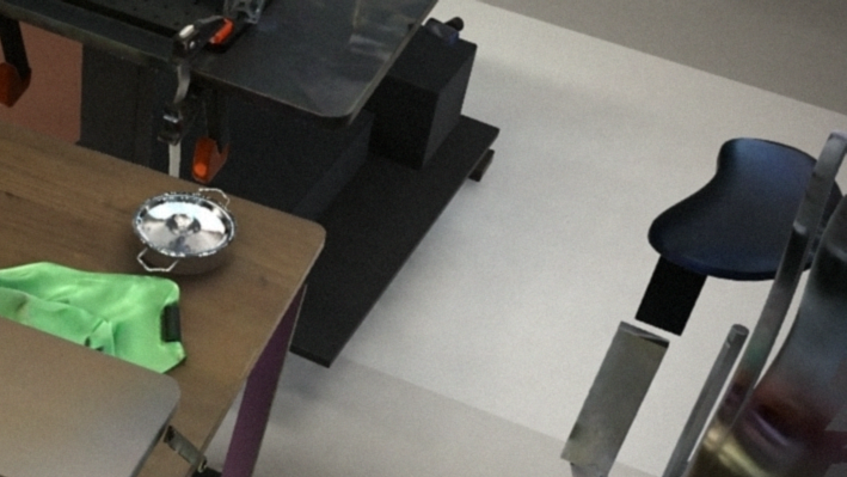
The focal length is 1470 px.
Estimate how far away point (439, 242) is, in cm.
265.6
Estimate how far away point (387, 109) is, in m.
2.483
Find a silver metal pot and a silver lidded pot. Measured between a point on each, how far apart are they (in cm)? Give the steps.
Silver metal pot: at (170, 265), depth: about 141.1 cm
Silver lidded pot: at (198, 233), depth: about 141.7 cm
Gap across the image: about 4.2 cm
Depth gap = 141.7 - 141.1 = 0.6 cm
Total distance = sqrt(gap across the image^2 + depth gap^2) = sqrt(4.2^2 + 0.6^2) = 4.2 cm
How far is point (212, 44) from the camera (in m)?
1.581
